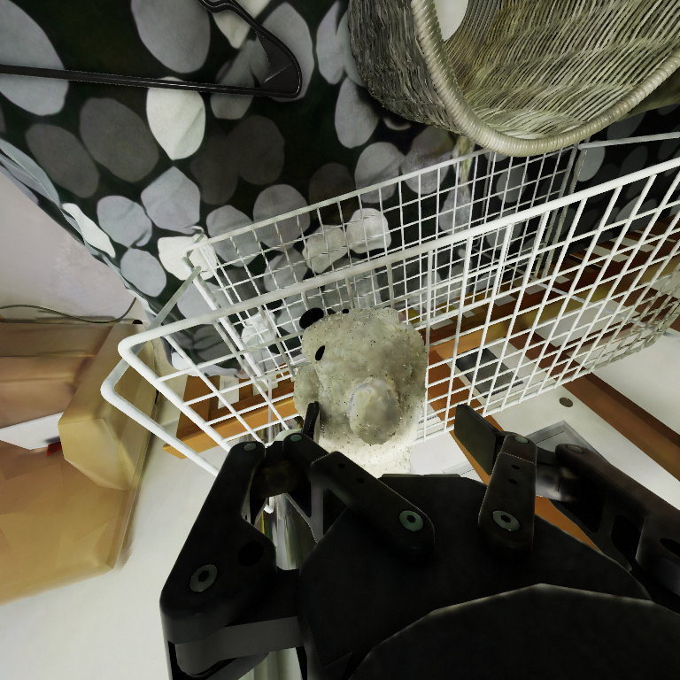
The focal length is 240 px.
1. How far off is the white wire rack seen at (x=191, y=247) from the wire shelf seen at (x=333, y=277)?
22.7 cm.
2. Would the white wire rack seen at (x=191, y=247) be more than 60 cm from the camera in this shot?
No.
3. Calculate the distance from the black clothes hanger seen at (x=283, y=79) to pixel (x=138, y=381).
123.1 cm.
4. Which has the larger depth value, the black clothes hanger seen at (x=283, y=79) or the wire shelf seen at (x=333, y=277)?
The black clothes hanger.
5. Which one is less deep in the scene, pixel (x=138, y=381) or pixel (x=396, y=300)?
Pixel (x=396, y=300).
6. How far is the grey wicker basket seen at (x=403, y=41) from where the picture was taken?
17.9 cm.
